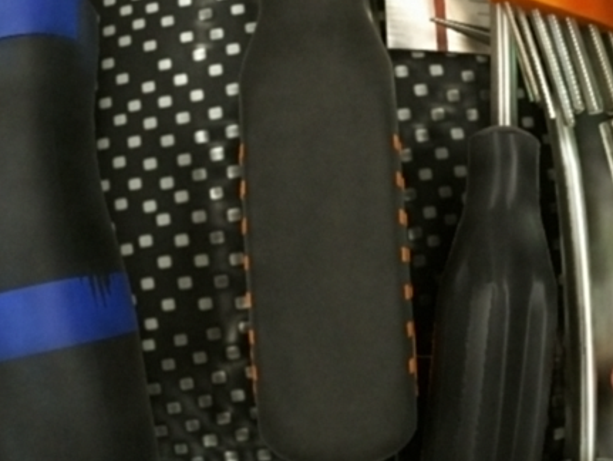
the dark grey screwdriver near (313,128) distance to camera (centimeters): 9
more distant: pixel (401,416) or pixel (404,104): pixel (404,104)
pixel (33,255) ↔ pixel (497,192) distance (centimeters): 8
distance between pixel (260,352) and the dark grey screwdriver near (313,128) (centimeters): 4
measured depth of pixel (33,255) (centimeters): 9
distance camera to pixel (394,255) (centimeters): 9
